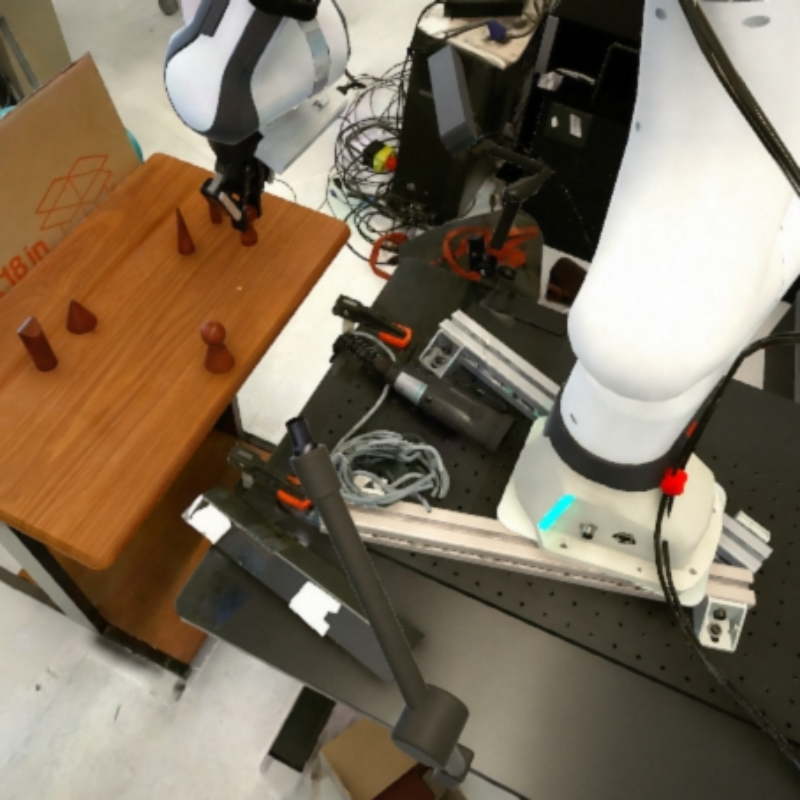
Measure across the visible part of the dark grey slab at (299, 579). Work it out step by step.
Real span ≈ 6.2 cm
Edge pixels: (283, 600), (320, 556)
Apparent span = √((320 - 283)² + (600 - 556)²) = 57 px
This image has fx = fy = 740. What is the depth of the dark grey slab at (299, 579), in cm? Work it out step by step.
Distance = focal length · real span / apparent span = 740 · 6.2 / 57 = 80.5 cm
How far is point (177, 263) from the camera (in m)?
1.03
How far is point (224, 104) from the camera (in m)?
0.63
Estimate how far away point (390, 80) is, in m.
2.55
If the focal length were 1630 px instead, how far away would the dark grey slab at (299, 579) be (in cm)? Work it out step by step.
Distance = focal length · real span / apparent span = 1630 · 6.2 / 57 = 177.3 cm
